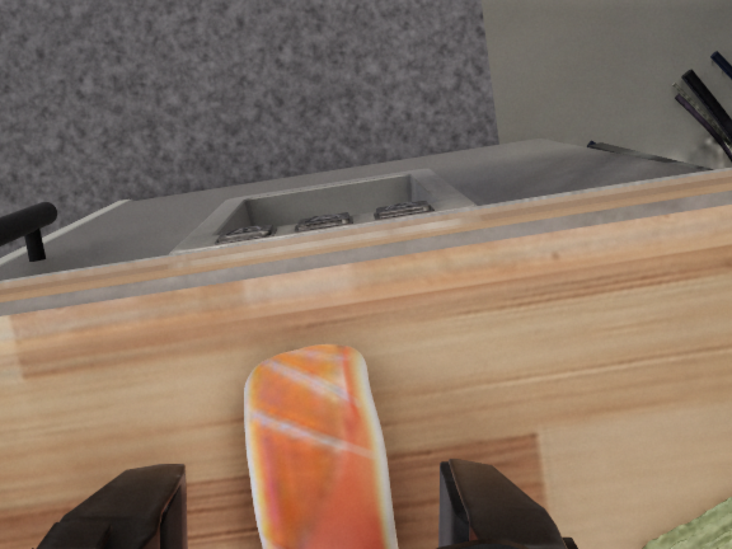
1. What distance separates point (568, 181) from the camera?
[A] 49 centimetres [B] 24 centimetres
A
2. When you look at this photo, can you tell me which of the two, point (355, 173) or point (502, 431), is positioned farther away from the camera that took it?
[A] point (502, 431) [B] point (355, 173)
B
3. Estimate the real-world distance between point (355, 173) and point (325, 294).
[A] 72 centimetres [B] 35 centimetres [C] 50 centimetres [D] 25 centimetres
C
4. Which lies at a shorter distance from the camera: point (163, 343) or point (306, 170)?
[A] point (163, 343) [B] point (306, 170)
A
